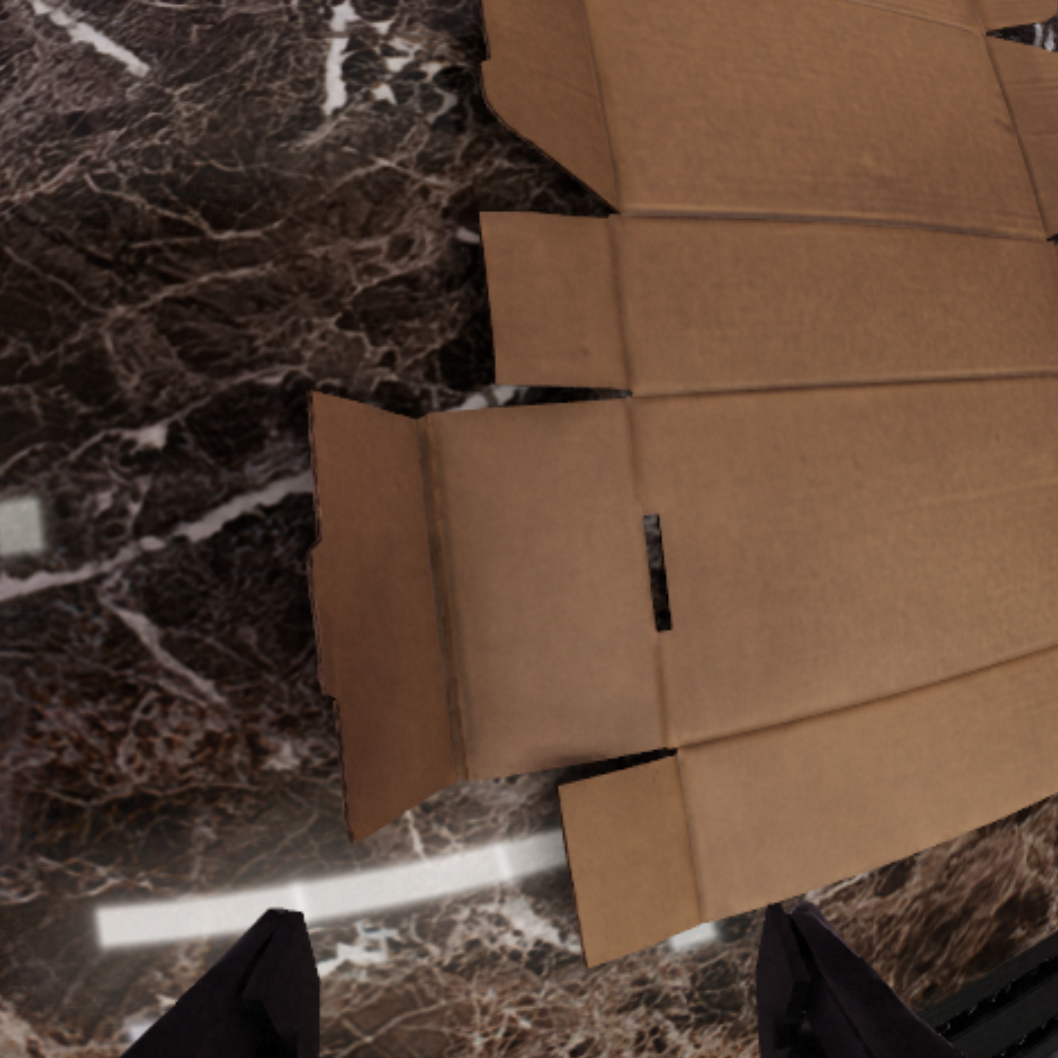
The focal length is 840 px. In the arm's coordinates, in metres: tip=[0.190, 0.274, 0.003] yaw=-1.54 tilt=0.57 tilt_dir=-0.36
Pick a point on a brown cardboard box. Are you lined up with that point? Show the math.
Brown cardboard box: at (856, 219)
Spot straight below the gripper: (438, 776)
Gap right in the picture: about 0.128 m
Gap up in the picture: about 0.151 m
Picture right, in the arm's axes = (cos(yaw), sin(yaw)) = (cos(-1.54), sin(-1.54)) = (0.031, -1.000)
Picture up, in the arm's axes = (-sin(yaw), cos(yaw)) = (1.000, 0.031)
Move = gap right * picture right + gap up * picture up = 0.128 * (0.031, -1.000) + 0.151 * (1.000, 0.031) = (0.155, -0.123) m
Goal = tip + move = (0.190, 0.274) + (0.155, -0.123) = (0.345, 0.151) m
Length of the move = sqrt(0.155^2 + (-0.123)^2) = 0.198 m
Lined up (within 0.02 m)? 0.198 >= 0.02, so no
